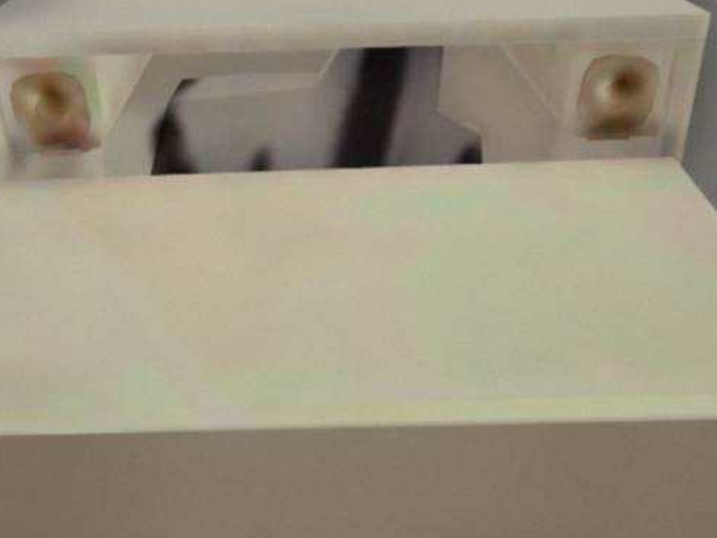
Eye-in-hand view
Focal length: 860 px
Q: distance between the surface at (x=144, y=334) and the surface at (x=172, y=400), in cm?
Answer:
About 0.8 centimeters.
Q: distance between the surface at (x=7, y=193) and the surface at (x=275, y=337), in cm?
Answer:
About 3.6 centimeters.
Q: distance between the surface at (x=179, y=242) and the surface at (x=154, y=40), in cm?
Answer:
About 1.9 centimeters.
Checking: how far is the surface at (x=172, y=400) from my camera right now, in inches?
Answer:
Close to 2.2 inches.
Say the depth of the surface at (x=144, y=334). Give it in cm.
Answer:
It's about 6.1 centimeters away.
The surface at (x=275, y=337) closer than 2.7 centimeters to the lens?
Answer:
no
